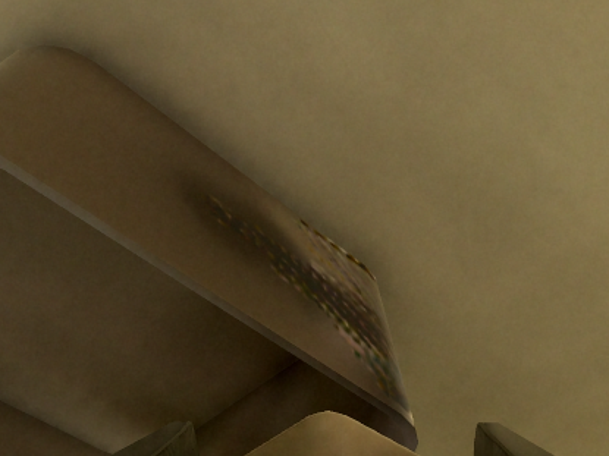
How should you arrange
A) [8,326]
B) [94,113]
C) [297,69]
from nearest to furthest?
[94,113] → [297,69] → [8,326]

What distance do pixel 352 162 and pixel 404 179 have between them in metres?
0.019

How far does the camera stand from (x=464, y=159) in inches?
9.88

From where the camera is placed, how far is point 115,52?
0.233 m

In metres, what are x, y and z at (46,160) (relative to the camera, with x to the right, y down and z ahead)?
(-0.061, -0.016, 0.181)

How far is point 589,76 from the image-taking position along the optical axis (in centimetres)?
22.9

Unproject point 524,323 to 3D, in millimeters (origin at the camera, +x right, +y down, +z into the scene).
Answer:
(89, 39, 299)

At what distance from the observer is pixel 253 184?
25.8cm

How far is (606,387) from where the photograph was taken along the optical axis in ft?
1.055

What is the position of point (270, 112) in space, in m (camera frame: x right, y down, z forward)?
(-0.011, -0.037, 0.243)

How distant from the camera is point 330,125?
245 mm

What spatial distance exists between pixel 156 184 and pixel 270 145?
0.053 m

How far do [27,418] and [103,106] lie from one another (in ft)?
0.601

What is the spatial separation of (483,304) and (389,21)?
0.409ft

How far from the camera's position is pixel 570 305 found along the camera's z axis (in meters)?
0.292

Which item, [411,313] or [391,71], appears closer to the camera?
[391,71]

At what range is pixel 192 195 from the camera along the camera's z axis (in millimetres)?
222

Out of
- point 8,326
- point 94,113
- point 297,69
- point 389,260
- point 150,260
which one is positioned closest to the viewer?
point 150,260

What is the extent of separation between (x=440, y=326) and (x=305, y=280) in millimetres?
88

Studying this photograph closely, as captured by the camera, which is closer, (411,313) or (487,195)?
(487,195)

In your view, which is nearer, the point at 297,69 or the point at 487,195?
the point at 297,69

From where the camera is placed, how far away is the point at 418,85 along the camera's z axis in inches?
9.24

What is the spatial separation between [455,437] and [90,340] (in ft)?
0.559
